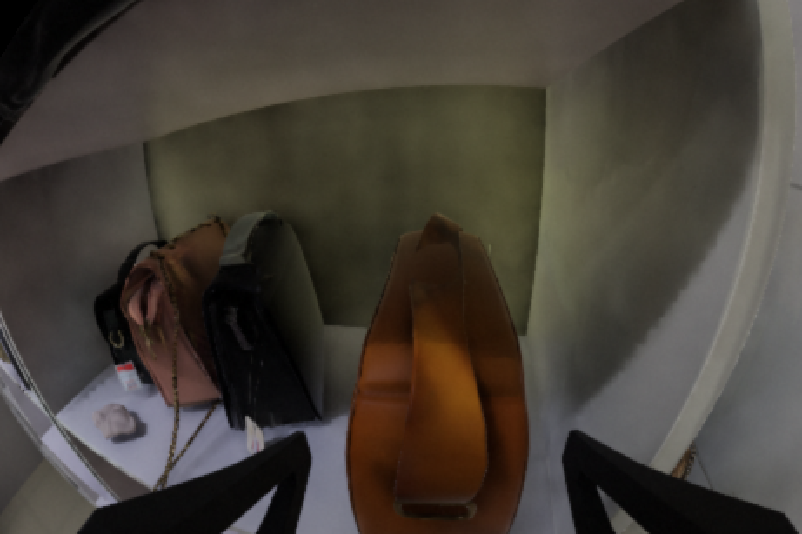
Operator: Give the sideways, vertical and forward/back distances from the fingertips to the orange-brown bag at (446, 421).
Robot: The fingertips need to go 0.1in to the right, 0.1in up and 0.5in forward.
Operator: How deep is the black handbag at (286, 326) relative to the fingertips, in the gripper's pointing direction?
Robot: That'd be 6.4in.
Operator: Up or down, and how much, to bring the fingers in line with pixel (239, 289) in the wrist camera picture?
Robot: Should be 0.6in up.
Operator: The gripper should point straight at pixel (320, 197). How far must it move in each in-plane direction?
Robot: Shift 5.9in to the left and 2.9in up.
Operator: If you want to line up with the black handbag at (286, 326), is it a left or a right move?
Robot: My answer: left.
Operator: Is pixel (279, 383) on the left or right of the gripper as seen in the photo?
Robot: Left for pixel (279, 383).
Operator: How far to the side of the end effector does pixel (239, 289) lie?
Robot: Close to 5.7in to the left.
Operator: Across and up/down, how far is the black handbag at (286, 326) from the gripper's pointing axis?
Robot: The sideways and vertical offset from the gripper's axis to the black handbag at (286, 326) is 5.1in to the left and 1.1in down.
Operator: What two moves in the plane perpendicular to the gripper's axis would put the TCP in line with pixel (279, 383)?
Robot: Aligning the claw with pixel (279, 383) in the gripper frame takes 5.7in to the left and 3.2in down.
